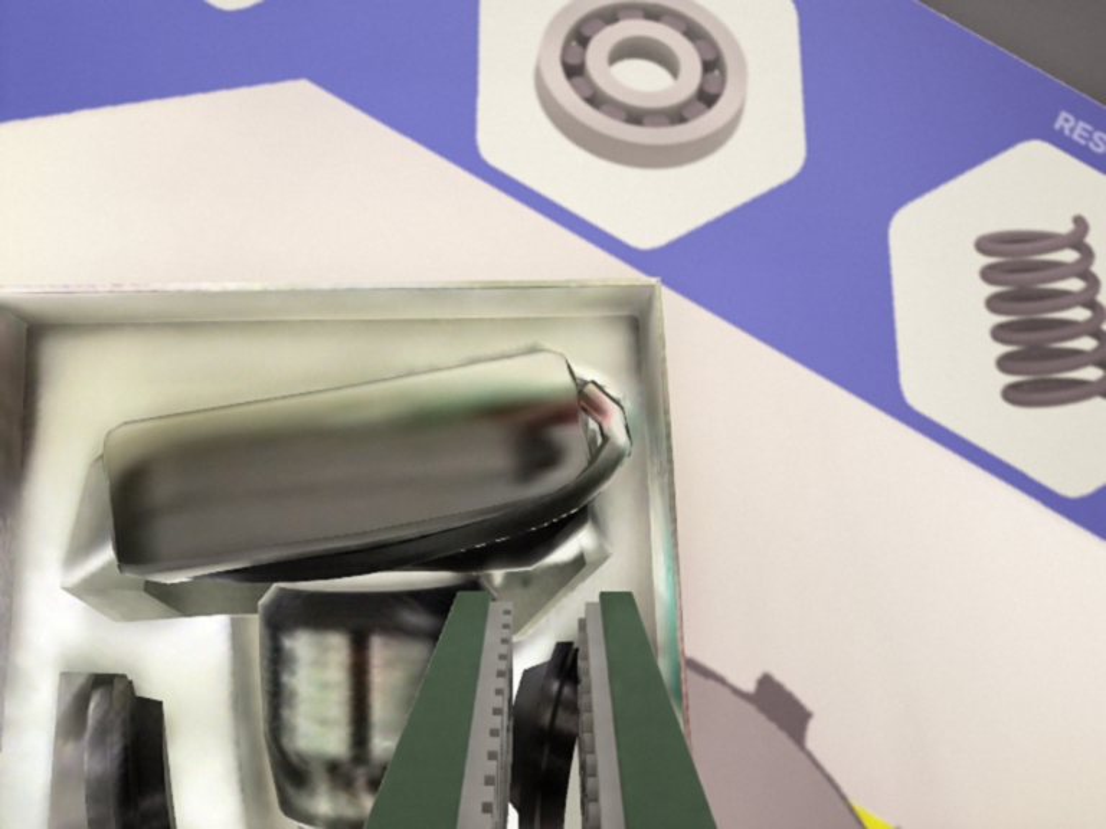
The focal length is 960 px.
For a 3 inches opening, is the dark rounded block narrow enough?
Yep.

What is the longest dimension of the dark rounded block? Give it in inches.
3.0 inches.

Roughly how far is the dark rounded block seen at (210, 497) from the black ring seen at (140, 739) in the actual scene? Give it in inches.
1.3 inches.

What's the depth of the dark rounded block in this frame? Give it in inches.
5.5 inches.

